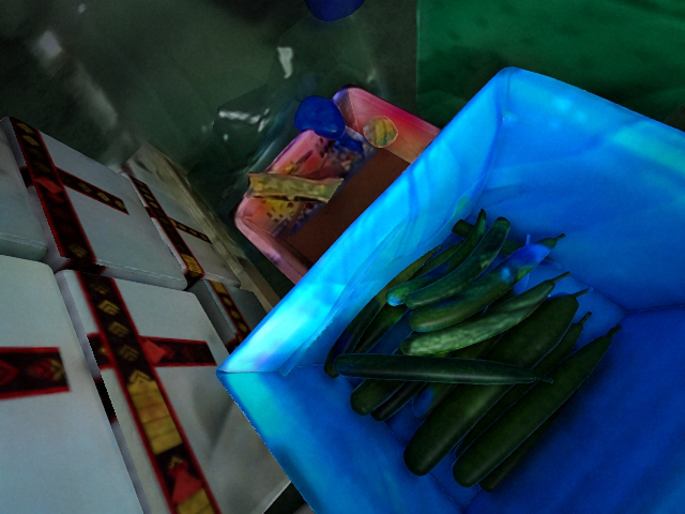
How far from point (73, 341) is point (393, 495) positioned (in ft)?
1.18

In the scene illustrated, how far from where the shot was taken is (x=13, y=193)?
388mm

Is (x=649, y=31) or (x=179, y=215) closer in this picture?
(x=649, y=31)

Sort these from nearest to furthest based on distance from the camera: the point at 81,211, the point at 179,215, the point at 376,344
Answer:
the point at 376,344 < the point at 81,211 < the point at 179,215

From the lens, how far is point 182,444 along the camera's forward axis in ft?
1.02

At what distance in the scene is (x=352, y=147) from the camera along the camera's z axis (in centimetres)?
67.8

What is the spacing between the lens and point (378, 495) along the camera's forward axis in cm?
25.1

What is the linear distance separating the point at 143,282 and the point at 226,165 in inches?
27.59

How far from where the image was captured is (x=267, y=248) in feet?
1.94

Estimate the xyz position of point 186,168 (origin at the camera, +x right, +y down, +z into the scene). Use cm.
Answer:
(-61.2, -34.7, 112.7)

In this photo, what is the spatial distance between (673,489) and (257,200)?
69.2cm

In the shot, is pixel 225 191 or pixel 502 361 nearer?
pixel 502 361

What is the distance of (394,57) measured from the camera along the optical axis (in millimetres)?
1026

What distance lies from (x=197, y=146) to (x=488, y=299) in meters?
1.20

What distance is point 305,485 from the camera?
0.23 m

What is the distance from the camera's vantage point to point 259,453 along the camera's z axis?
0.39 meters

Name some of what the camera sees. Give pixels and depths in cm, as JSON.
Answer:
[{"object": "cucumber", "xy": [454, 418], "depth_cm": 33.9}]

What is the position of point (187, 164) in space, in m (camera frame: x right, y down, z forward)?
(-0.611, -0.366, 1.132)
